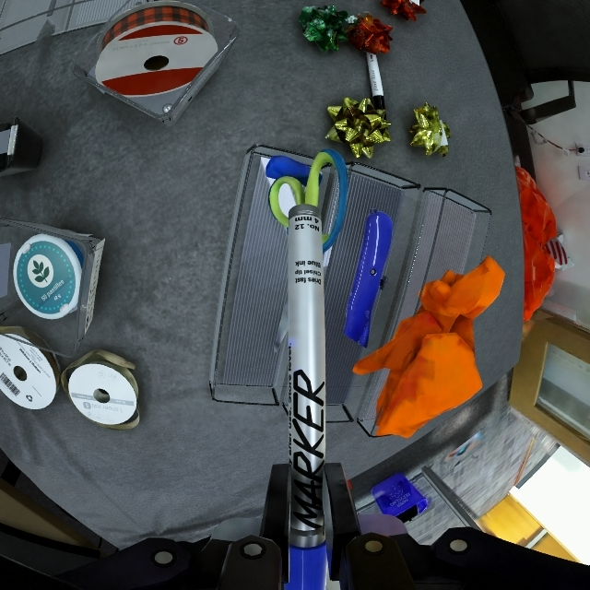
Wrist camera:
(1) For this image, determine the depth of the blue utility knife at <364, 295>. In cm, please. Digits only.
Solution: 28
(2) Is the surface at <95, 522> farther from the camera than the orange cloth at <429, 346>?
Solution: Yes
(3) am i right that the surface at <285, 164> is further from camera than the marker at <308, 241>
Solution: Yes
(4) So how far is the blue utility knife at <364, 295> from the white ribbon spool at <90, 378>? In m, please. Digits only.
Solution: 0.30
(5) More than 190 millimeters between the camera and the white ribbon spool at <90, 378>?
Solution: Yes
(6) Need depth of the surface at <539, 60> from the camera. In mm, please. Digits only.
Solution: 545
